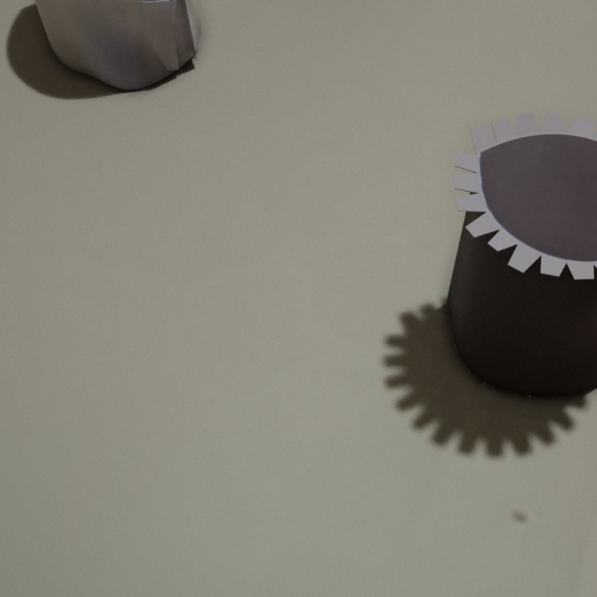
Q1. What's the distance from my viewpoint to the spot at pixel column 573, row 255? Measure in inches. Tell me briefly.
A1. Looks like 11.5in.

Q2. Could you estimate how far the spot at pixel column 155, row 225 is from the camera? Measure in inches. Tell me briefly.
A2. I'd estimate 12.7in.

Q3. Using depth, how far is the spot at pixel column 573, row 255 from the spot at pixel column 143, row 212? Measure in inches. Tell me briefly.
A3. About 4.9in apart.

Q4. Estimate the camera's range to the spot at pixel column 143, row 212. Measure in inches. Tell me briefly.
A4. About 12.8in from the camera.

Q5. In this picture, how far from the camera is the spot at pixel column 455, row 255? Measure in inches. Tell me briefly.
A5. Maybe 12.2in.

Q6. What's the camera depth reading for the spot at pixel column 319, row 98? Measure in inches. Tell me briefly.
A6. Somewhere near 13.8in.

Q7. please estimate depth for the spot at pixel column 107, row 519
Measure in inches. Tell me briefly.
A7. 10.5in or so.

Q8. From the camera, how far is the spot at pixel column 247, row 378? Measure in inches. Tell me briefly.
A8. Looks like 11.4in.

